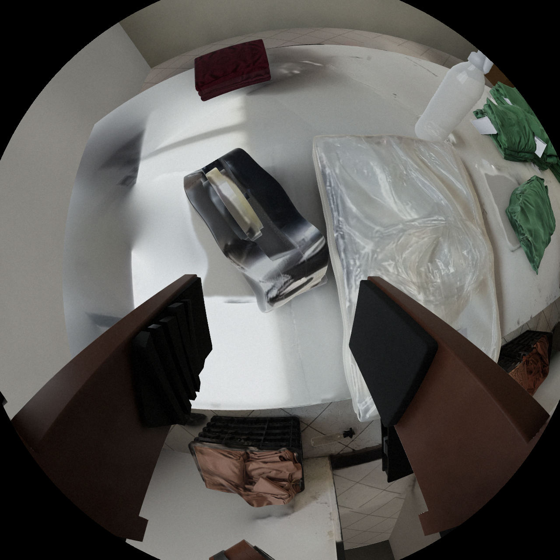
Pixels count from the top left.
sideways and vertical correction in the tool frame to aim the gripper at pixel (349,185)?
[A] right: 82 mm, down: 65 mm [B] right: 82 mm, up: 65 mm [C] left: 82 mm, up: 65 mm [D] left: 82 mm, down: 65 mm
B
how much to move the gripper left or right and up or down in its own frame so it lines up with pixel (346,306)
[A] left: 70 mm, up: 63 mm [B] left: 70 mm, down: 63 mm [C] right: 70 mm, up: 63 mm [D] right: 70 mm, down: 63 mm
D
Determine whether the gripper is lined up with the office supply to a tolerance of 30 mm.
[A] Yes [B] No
B
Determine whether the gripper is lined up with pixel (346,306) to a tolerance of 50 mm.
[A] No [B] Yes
A
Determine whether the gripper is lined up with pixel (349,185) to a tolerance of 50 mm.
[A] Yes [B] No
B
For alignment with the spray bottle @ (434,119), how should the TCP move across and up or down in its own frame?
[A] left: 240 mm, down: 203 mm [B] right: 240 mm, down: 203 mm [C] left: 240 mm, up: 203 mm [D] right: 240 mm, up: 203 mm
D
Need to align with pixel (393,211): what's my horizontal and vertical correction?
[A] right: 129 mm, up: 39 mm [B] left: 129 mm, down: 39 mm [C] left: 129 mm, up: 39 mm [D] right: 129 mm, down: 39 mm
A
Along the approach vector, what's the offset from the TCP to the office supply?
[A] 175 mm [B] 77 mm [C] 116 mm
C
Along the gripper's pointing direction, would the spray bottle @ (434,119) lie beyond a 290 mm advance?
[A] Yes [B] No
B
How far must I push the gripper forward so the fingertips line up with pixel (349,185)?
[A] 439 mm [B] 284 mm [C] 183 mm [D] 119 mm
C
